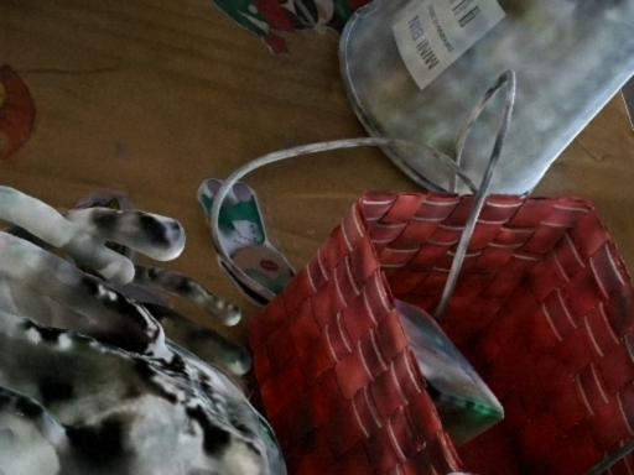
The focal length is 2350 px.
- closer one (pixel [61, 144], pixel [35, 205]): pixel [35, 205]
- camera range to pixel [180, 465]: 74 cm
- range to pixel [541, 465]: 95 cm
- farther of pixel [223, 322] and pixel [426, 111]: pixel [426, 111]
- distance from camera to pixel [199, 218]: 93 cm
